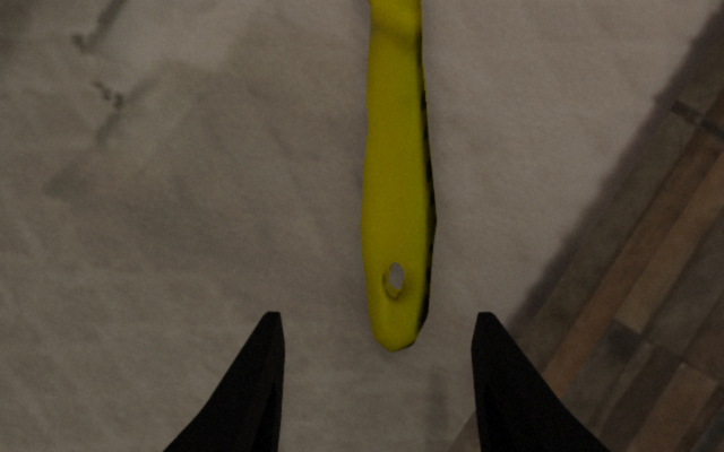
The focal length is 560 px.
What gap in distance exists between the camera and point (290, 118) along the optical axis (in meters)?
0.16

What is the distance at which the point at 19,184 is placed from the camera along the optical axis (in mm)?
166

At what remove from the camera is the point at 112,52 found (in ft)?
0.53

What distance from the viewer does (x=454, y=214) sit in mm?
167

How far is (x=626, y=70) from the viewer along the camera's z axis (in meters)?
0.16

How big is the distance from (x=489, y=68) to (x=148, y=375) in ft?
0.45

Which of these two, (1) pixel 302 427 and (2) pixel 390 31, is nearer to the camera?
(2) pixel 390 31

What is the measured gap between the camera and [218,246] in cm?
16.8

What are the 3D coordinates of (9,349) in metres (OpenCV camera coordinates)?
(-0.108, 0.038, 0.172)

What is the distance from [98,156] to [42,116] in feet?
0.06

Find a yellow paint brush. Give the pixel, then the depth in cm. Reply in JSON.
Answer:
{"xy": [386, 207], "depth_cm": 15.9}

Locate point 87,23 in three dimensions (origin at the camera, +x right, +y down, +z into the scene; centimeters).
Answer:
(-7.9, -5.8, 16.1)

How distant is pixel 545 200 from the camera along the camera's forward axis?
166 millimetres

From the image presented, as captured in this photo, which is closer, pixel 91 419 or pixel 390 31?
pixel 390 31

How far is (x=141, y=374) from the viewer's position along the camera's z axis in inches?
6.80

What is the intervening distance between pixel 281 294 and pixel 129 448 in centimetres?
6.9

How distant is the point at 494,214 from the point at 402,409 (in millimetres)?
67
